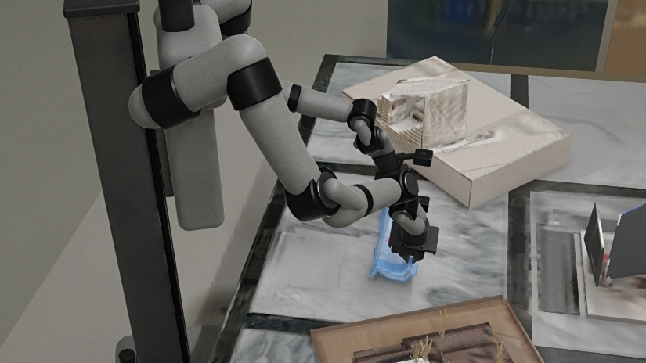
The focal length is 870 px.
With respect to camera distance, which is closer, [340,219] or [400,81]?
[340,219]

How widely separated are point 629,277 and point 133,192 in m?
1.096

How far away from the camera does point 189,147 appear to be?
1.615 metres

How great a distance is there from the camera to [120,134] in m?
1.611

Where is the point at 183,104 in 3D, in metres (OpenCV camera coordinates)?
(-0.230, -0.127, 1.437)

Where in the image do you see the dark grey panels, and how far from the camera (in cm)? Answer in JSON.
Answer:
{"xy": [630, 279], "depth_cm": 193.4}

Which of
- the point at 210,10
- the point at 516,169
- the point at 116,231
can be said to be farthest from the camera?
the point at 516,169

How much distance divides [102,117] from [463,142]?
3.309 ft

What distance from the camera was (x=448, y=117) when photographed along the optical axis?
7.233ft

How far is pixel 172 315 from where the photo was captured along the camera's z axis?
189.2 centimetres

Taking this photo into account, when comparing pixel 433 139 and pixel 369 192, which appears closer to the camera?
pixel 369 192

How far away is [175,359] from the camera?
1.970 meters

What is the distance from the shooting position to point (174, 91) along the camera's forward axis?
142.6 cm

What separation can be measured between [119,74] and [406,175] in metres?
0.582

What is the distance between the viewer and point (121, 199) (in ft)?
5.555

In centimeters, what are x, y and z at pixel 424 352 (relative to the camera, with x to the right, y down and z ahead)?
(19.2, 32.2, 163.8)

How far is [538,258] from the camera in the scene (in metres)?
2.013

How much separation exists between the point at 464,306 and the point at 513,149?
20.67 inches
